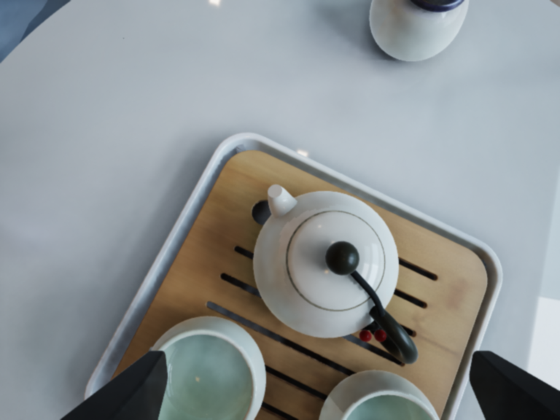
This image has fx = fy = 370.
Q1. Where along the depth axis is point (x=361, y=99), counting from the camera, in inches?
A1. ~11.2 inches

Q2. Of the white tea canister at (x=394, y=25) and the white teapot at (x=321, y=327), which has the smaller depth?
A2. The white teapot

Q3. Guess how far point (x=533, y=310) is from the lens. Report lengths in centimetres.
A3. ~26.1 centimetres

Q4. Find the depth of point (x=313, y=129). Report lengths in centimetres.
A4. ~27.8 centimetres

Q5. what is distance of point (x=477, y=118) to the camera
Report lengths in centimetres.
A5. ~28.6 centimetres

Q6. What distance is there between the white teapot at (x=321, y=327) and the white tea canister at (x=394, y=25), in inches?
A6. ~8.1 inches

